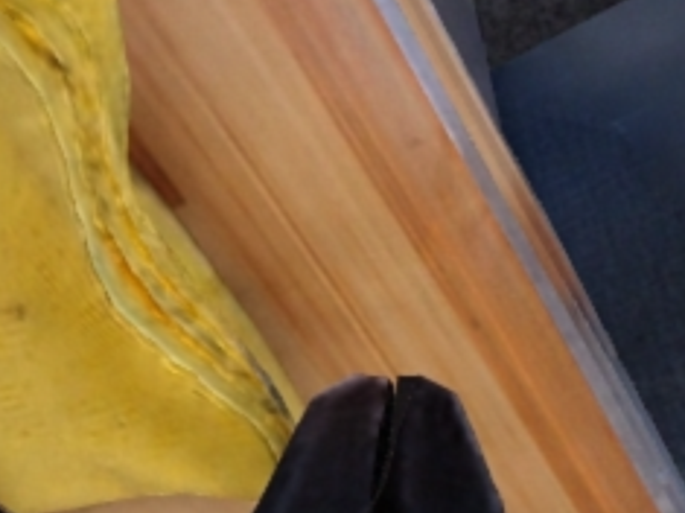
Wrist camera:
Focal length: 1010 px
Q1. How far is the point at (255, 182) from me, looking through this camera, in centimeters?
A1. About 18.2 cm.

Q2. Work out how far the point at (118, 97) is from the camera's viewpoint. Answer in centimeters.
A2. About 14.4 cm.

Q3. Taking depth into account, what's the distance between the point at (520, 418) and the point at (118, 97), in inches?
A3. About 4.2 in.

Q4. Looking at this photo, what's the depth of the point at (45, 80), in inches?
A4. About 5.3 in.

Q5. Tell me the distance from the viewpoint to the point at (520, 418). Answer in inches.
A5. About 8.1 in.

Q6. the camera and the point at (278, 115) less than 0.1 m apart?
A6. No.

